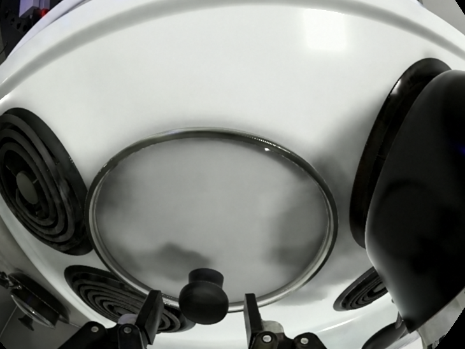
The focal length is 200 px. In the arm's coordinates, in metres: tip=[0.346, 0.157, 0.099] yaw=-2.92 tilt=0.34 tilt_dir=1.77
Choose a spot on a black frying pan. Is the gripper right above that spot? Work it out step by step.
Black frying pan: pixel (45, 298)
Where the gripper would land: (204, 277)
Error right in the picture ≈ -0.370 m
Error up in the picture ≈ -0.227 m
Picture right, in the arm's axes = (cos(yaw), sin(yaw)) = (cos(-2.92), sin(-2.92)) = (-0.976, -0.220)
Picture up, in the arm's axes = (-sin(yaw), cos(yaw)) = (0.220, -0.976)
Move = error right × picture right + error up × picture up = -0.370 × (-0.976, -0.220) + (-0.227) × (0.220, -0.976) = (0.311, 0.303) m
New position = tip + move = (0.346, 0.157) + (0.311, 0.303) = (0.657, 0.460) m
Distance to move = √(0.311² + 0.303²) = 0.434 m
Lined up (within 0.02 m)? 0.434 ≥ 0.02, so no
